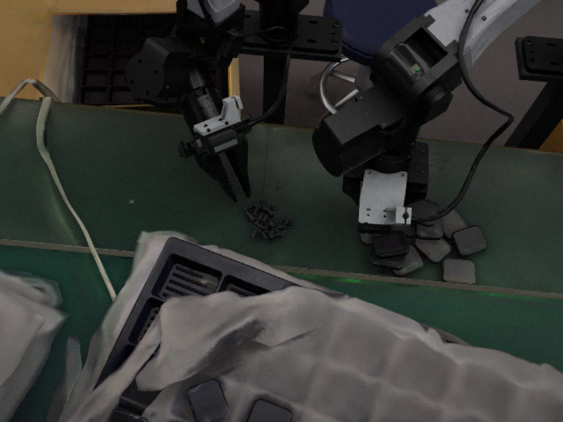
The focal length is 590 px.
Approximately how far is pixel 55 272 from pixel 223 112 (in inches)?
12.05

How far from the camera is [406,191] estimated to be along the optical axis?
0.744 meters

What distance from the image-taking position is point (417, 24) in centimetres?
59.0

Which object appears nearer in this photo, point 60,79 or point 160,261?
point 160,261

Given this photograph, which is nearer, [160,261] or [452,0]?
[452,0]

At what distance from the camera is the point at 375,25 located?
1.388 metres

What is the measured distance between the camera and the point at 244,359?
675mm

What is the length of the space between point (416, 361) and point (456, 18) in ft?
1.227

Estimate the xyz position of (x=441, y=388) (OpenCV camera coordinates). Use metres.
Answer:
(0.179, 0.199, 0.664)

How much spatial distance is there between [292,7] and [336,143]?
0.314 metres

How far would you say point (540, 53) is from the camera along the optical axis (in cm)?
95.3

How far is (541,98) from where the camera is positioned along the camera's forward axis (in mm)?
1063

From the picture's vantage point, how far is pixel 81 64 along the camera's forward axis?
4.845 ft

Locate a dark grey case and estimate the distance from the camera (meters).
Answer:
(208,396), 0.648 meters

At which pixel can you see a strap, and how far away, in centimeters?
(10, 96), 89.7 centimeters

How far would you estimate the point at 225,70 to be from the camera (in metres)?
1.547

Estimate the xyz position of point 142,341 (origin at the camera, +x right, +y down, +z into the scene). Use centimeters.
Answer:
(-15.7, 14.8, 67.1)

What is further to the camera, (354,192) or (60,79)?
(60,79)

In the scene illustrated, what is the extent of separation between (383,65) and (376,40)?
81.1 centimetres
